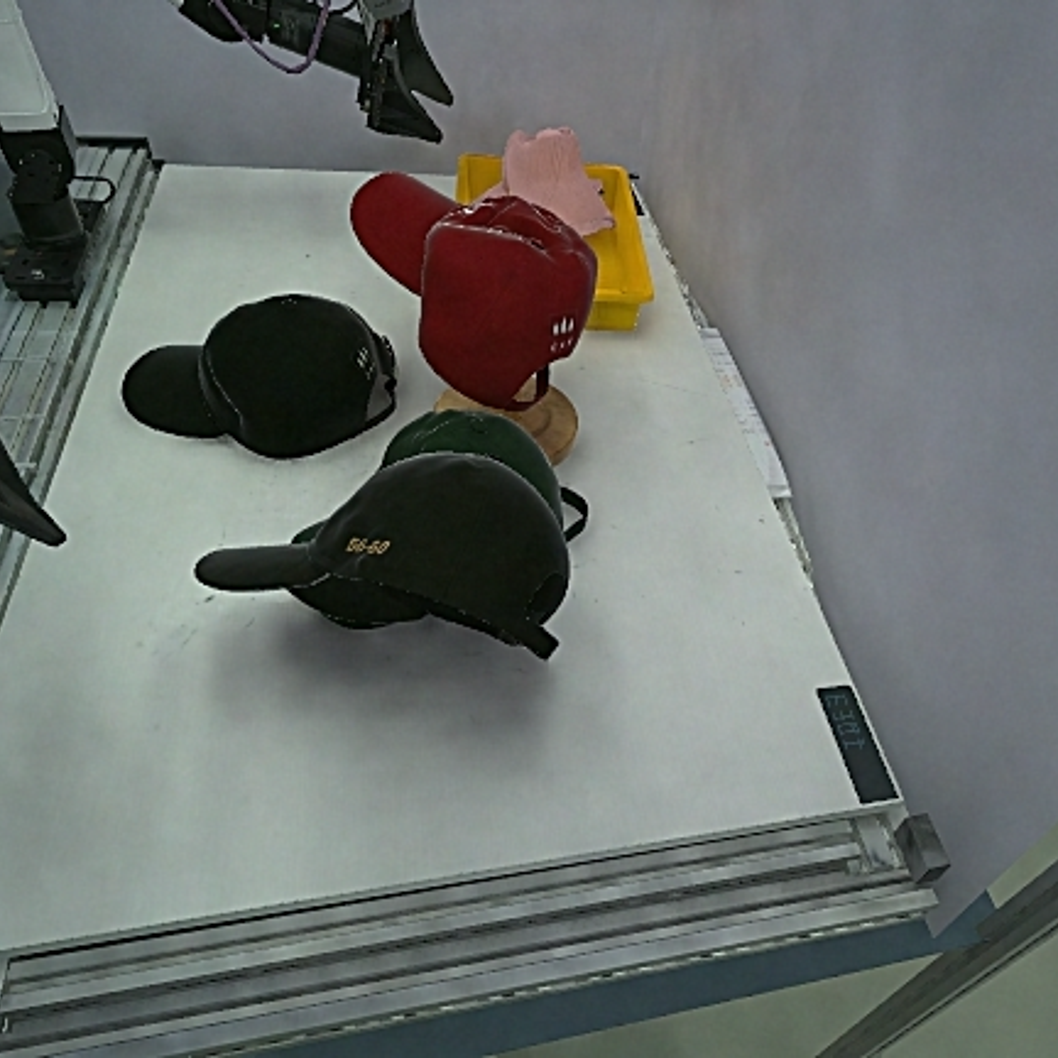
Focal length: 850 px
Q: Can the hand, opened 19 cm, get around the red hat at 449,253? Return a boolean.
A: False
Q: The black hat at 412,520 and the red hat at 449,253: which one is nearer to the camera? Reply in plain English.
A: The nearer to the camera, of the black hat at 412,520 and the red hat at 449,253, is the black hat.
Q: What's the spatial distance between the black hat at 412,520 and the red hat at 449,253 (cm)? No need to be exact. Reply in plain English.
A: The segment joining the black hat at 412,520 and the red hat at 449,253 has a length of 28 cm.
